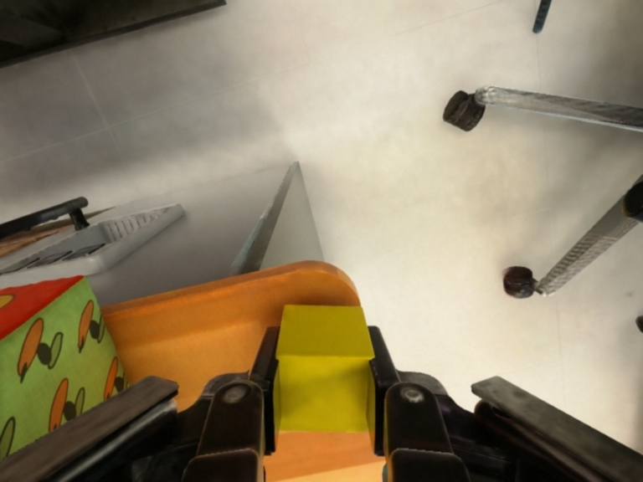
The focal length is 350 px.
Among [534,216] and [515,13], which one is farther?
[534,216]

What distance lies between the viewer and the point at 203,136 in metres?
0.66

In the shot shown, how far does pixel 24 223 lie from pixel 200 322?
0.36 meters

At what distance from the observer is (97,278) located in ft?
0.78

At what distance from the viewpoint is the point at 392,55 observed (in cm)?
62.3

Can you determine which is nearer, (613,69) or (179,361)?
(179,361)

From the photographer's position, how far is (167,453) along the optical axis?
0.233ft

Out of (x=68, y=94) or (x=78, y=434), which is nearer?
(x=78, y=434)

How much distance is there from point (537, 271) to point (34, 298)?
875 millimetres

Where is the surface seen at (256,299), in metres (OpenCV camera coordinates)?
(-0.026, 0.023, 0.137)

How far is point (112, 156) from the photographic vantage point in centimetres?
67.1

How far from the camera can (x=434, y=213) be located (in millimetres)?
722

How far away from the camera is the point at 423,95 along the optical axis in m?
0.65

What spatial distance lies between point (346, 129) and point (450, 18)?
0.843 ft

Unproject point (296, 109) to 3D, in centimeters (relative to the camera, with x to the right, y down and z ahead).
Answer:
(-4.6, -24.8, 64.9)

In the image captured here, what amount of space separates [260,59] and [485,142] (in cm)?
45.3

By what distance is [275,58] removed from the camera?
0.62 m
